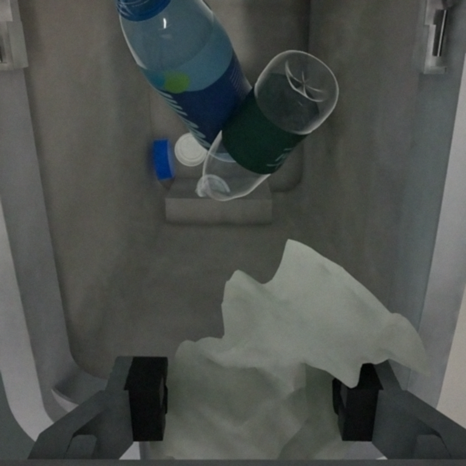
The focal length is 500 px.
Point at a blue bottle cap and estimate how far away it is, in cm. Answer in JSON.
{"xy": [164, 149], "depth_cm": 48.0}
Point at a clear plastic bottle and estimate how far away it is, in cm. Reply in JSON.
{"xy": [298, 93], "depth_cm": 32.5}
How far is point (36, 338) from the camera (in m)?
0.206
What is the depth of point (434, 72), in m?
0.170
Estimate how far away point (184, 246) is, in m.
0.414
